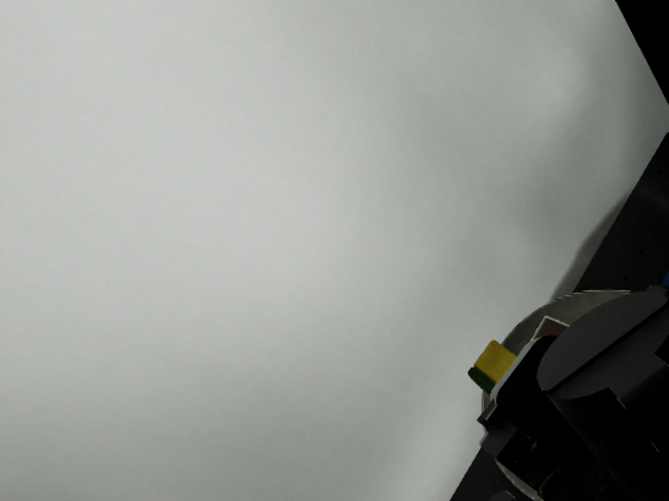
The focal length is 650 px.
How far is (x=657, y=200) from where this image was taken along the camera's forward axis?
0.596m

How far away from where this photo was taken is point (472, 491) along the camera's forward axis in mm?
556

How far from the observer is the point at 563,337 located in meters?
0.255

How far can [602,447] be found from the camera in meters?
0.223

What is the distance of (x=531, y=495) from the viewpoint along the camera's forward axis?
0.497m

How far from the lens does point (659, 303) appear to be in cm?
22.3

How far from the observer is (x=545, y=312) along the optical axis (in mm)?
579
